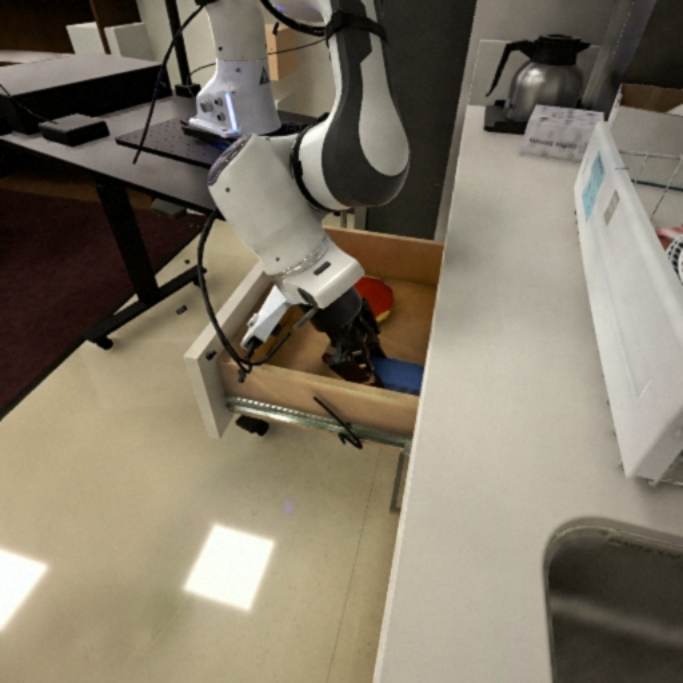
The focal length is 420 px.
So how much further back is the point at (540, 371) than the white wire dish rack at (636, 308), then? ~9 cm.
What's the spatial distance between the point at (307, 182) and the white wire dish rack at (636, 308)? ~34 cm.
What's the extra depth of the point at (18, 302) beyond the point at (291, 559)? ~79 cm.
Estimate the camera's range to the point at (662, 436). ~26 cm.
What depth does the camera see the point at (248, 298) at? ~59 cm.
